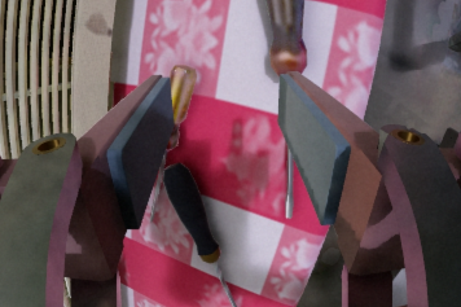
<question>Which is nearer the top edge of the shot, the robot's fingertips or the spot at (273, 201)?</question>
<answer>The robot's fingertips are nearer the top of the shot than the spot at (273, 201).</answer>
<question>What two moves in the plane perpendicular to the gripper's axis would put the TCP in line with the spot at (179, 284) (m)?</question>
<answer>The gripper should go 0.051 metres to the left and 0.277 metres down.</answer>
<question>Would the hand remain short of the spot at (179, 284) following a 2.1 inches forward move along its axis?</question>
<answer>Yes.</answer>
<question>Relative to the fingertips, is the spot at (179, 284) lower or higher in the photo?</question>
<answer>In the photo, the spot at (179, 284) appears lower than the fingertips.</answer>
